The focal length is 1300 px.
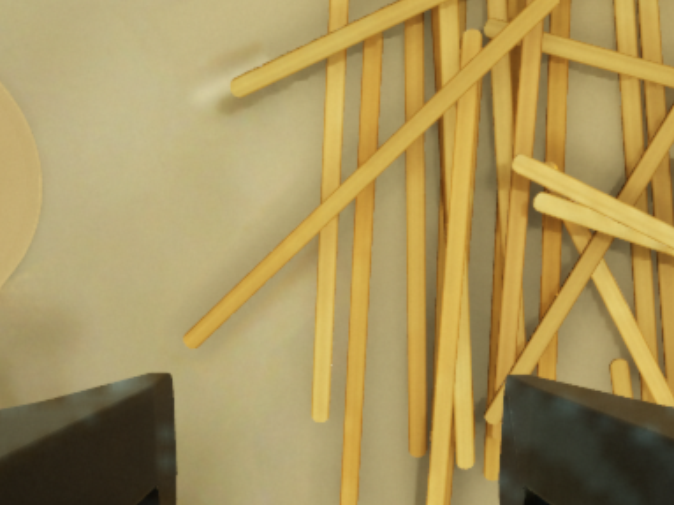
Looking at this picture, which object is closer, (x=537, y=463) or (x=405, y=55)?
(x=537, y=463)

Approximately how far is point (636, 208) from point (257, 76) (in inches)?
3.87

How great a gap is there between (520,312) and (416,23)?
3.13 inches

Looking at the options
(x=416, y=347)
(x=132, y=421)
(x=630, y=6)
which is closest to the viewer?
(x=132, y=421)

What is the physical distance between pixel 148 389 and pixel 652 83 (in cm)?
24.0

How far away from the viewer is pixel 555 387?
117 mm

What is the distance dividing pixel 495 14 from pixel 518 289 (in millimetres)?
70

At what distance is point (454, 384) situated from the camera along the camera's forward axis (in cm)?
34.1

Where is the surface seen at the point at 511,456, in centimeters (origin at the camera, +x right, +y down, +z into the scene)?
(1.8, 2.1, 13.1)

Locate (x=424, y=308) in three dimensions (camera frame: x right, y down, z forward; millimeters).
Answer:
(23, 15, 344)

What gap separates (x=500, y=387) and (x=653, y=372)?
1.59 inches

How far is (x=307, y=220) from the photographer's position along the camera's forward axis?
33.4cm

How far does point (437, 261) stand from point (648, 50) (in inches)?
2.96

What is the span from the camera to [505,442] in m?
0.134

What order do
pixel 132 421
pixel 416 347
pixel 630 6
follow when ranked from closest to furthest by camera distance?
pixel 132 421, pixel 630 6, pixel 416 347

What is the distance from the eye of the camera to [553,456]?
0.362 ft

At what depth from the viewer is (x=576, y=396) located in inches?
4.28

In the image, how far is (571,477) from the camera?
105mm

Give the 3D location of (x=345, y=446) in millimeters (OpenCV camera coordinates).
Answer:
(2, 53, 354)

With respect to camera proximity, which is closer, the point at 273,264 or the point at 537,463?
the point at 537,463

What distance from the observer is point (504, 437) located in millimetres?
135

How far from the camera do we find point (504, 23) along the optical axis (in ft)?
1.054
